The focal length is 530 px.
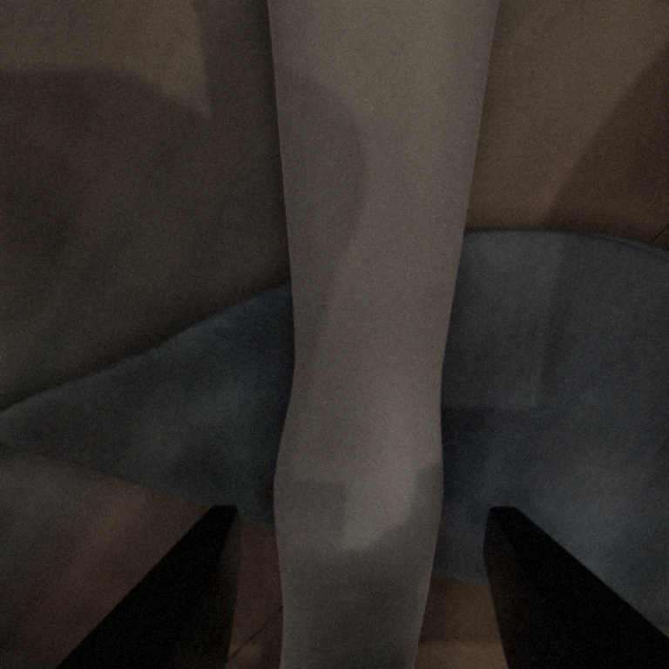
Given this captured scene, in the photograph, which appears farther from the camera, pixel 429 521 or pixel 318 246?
pixel 429 521

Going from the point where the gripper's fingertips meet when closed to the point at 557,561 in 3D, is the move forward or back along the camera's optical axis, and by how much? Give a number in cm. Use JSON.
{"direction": "back", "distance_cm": 1.8}

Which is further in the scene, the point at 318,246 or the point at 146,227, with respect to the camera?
the point at 146,227

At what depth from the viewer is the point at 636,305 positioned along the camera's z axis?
0.083 m

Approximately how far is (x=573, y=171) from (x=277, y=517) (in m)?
0.069

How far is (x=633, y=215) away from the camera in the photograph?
8.6 cm

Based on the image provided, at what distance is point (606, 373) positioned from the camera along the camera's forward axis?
0.279ft

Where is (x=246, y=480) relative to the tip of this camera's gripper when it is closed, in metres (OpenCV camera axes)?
(-0.020, -0.007, 0.006)

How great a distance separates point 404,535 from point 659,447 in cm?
5.1

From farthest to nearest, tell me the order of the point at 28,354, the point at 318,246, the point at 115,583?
the point at 115,583, the point at 28,354, the point at 318,246

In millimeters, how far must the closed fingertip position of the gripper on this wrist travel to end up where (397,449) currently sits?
30

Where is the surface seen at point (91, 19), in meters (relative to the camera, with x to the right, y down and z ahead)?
(-0.034, -0.044, 0.075)

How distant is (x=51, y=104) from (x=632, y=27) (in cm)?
8.5

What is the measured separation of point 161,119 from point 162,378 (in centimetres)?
4.0

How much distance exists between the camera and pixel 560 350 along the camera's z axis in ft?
0.274

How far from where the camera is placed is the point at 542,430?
0.088 metres

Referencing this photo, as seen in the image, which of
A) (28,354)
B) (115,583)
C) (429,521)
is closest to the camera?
(429,521)

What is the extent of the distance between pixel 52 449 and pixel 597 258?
0.314ft

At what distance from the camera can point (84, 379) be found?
3.37 inches

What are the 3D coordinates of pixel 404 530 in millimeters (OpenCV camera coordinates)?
(10, 27, 72)

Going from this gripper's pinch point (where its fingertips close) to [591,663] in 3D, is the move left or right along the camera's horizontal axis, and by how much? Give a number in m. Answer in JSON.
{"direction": "right", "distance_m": 0.022}

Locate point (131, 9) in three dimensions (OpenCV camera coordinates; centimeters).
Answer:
(-2.8, -4.5, 7.4)

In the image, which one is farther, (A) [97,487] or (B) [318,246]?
(A) [97,487]

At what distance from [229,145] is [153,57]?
0.61 inches

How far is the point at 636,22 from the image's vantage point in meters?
0.076

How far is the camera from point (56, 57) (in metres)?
0.076

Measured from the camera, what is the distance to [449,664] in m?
0.124
